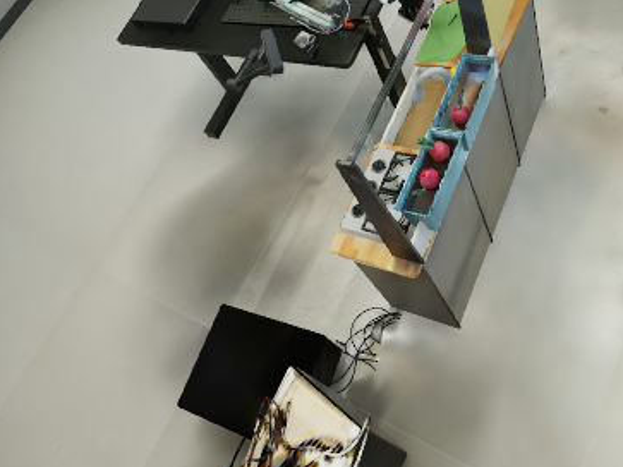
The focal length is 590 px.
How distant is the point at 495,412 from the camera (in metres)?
1.96

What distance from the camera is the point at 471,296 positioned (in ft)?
7.08

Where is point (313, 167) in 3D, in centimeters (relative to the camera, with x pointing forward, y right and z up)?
(271.5, 0.7, 30.4)

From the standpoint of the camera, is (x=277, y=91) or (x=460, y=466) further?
(x=277, y=91)

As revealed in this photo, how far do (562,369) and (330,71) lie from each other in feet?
5.76

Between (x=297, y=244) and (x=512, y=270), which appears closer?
(x=512, y=270)

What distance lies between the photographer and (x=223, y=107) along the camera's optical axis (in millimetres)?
3062

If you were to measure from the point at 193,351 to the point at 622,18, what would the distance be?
224.9cm

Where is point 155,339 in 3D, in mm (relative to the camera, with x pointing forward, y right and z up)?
(2631, -691, -465)

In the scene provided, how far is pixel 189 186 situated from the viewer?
9.770 feet

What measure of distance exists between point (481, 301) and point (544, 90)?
90.3 centimetres

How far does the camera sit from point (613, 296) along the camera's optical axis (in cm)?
197.2

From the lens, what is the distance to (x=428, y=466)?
196.6cm

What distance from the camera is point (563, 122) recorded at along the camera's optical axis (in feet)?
7.61

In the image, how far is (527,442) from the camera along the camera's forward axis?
188.4cm

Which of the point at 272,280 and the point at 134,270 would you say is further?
the point at 134,270

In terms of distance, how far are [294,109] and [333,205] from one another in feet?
2.10
